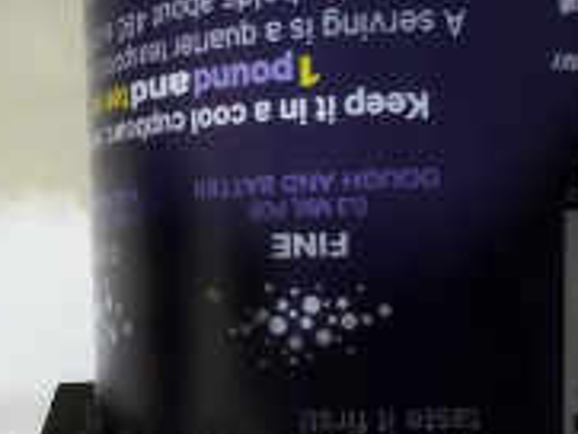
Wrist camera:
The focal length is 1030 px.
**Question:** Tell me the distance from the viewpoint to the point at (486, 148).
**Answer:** 117 mm.

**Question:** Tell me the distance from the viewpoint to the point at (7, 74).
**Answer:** 394 mm.

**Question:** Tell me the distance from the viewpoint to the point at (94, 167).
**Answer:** 142 mm.

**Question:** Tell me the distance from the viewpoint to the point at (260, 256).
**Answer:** 119 mm.

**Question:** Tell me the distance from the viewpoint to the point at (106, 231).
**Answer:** 137 mm.

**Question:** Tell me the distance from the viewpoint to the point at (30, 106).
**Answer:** 394 mm.

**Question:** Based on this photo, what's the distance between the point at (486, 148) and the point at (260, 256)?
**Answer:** 28 mm.

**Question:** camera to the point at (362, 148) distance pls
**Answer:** 116 mm.

